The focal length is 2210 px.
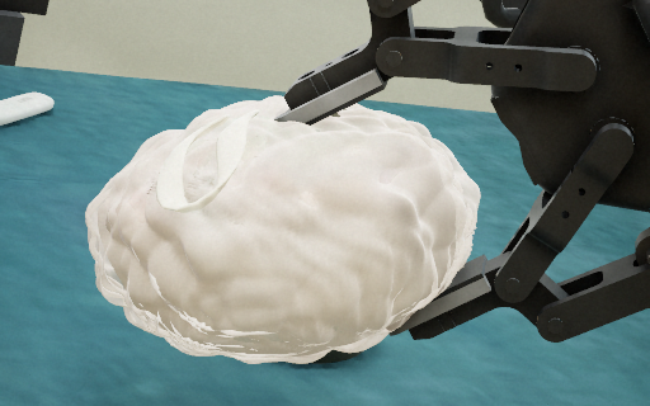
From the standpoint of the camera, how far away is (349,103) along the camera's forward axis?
0.701 metres

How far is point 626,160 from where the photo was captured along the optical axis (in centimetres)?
68.7

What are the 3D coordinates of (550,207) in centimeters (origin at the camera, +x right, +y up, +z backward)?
(7.1, -0.1, -69.6)

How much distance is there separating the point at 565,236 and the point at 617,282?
24 mm

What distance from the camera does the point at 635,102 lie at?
2.265 feet

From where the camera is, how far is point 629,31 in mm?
685

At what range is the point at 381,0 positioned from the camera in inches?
27.12

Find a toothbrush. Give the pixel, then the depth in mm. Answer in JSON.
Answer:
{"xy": [39, 100], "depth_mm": 1080}

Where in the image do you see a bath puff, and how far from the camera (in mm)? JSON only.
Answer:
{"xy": [218, 258], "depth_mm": 661}

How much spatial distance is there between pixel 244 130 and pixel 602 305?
0.421ft

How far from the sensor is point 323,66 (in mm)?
711

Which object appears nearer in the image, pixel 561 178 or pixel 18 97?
pixel 561 178

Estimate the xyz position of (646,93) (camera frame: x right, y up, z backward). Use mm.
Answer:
(100, 34, -689)

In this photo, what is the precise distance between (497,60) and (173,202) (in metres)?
0.110

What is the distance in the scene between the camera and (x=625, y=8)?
682mm

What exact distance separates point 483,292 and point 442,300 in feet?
0.044

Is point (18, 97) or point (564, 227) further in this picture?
point (18, 97)

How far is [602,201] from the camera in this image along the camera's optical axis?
701 millimetres

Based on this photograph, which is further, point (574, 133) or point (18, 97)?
point (18, 97)
